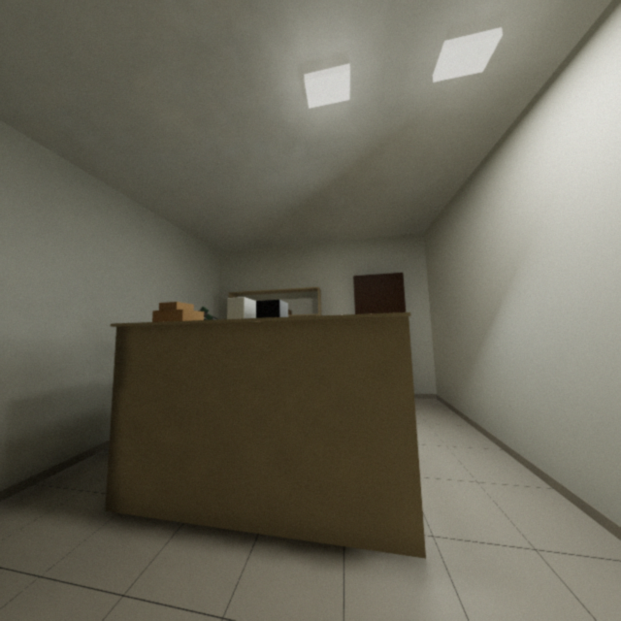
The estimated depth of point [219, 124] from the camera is 1.57 meters.
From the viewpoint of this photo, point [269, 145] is 1.75 meters away.
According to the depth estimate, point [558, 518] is 1.19 meters from the camera.
